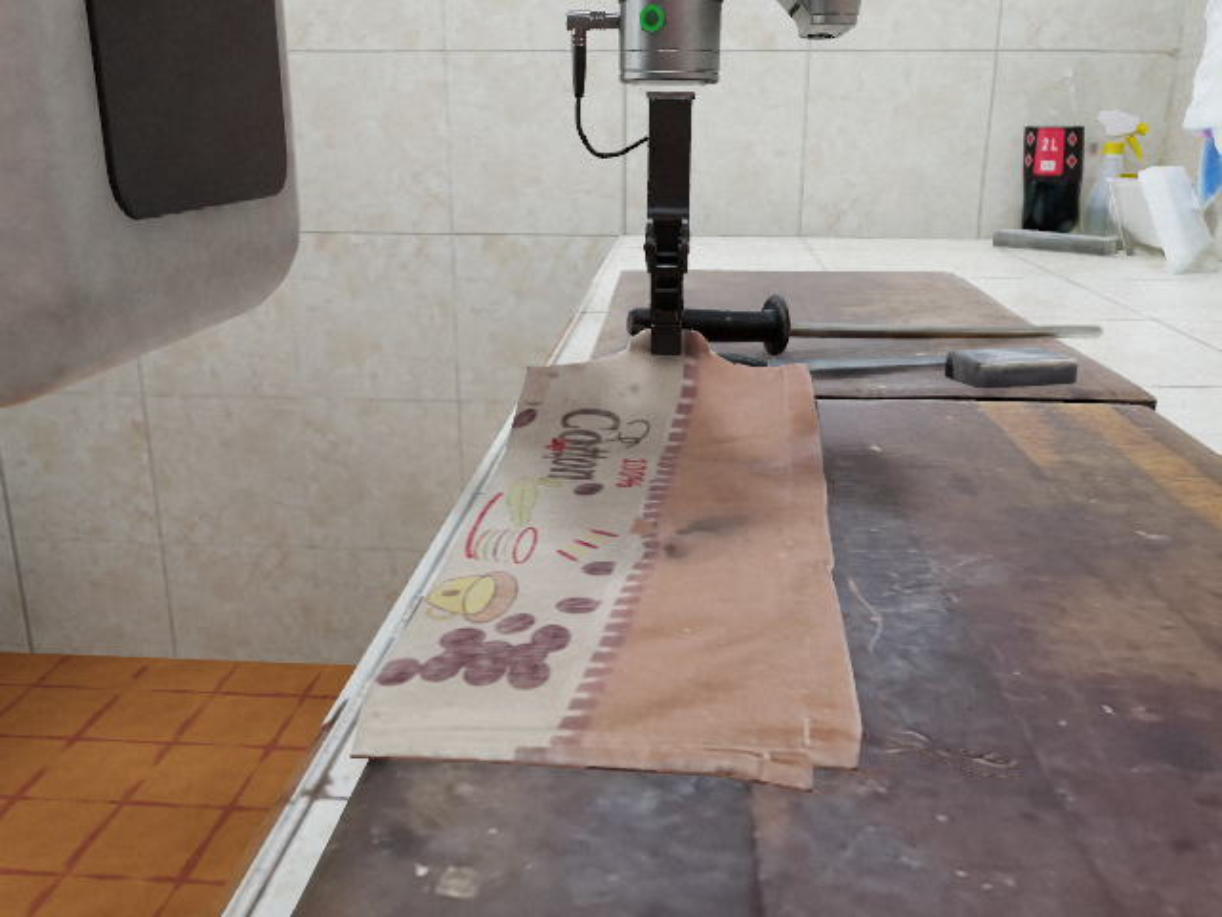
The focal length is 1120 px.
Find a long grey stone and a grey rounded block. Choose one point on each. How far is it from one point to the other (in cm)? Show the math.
Long grey stone: at (1033, 237), depth ≈ 184.2 cm
Grey rounded block: at (1001, 373), depth ≈ 77.8 cm
Gap in the image plane ≈ 52.3 cm
Depth gap = 184.2 − 77.8 = 106.4 cm
Straight-line distance = √(gap in the image plane² + depth gap²) = √(52.3² + 106.4²) = 118.6 cm
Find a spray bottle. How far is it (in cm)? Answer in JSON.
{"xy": [1112, 161], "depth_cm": 185.5}
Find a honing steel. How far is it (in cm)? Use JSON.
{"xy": [776, 337], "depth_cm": 88.5}
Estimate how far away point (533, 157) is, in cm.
202.4
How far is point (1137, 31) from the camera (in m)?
1.89
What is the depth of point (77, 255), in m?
0.29
